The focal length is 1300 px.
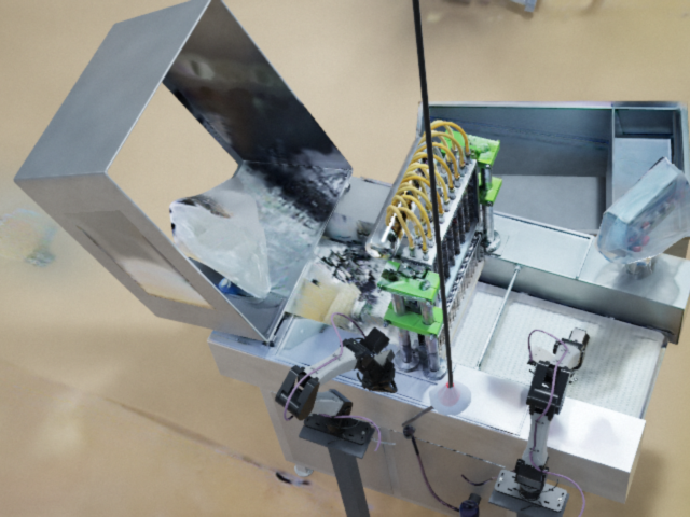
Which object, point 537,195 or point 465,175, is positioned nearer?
point 465,175

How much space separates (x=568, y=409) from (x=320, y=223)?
103.2 cm

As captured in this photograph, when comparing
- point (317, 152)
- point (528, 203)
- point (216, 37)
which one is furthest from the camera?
point (528, 203)

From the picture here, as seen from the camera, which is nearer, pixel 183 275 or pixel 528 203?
pixel 183 275

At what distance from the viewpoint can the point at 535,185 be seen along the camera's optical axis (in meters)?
5.43

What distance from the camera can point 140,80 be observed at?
12.556ft

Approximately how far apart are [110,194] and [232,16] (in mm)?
719

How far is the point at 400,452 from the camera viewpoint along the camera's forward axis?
14.291 feet

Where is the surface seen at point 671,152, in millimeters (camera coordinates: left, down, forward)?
(-1312, -427, 5228)

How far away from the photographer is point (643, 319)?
13.771 ft

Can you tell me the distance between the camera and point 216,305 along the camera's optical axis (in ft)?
13.15

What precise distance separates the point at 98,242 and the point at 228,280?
1.539 feet

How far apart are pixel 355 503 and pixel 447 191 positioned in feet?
3.86

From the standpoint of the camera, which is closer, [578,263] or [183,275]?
[183,275]

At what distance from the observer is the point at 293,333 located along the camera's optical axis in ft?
13.65

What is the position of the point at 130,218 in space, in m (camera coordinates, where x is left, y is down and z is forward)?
(0.620, -0.117, 3.748)

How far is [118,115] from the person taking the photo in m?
3.76

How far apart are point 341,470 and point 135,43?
1486 millimetres

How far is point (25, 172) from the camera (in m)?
3.88

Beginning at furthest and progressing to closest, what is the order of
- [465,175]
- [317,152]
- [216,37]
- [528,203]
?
[528,203]
[317,152]
[216,37]
[465,175]

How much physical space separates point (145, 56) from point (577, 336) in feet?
5.04

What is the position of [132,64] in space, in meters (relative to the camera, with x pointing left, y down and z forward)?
(0.648, -0.592, 3.937)

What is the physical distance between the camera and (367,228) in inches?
173.93
